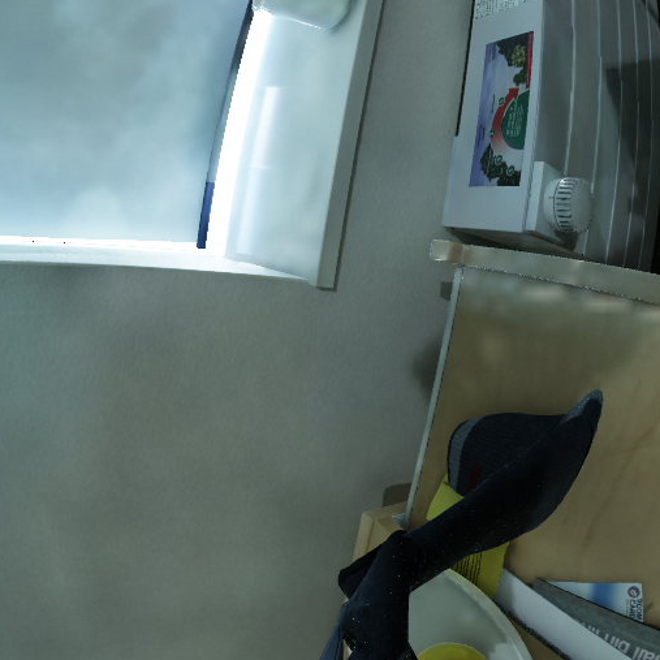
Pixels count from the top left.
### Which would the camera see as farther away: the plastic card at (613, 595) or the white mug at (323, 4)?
the white mug

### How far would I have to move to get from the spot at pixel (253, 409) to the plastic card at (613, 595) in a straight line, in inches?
14.7in

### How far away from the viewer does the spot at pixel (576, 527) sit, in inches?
9.4in

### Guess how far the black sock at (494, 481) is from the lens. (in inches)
5.9in

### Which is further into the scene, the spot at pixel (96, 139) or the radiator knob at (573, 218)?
the spot at pixel (96, 139)

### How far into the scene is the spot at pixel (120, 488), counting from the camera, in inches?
14.9in

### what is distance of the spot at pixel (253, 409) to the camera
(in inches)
17.1in

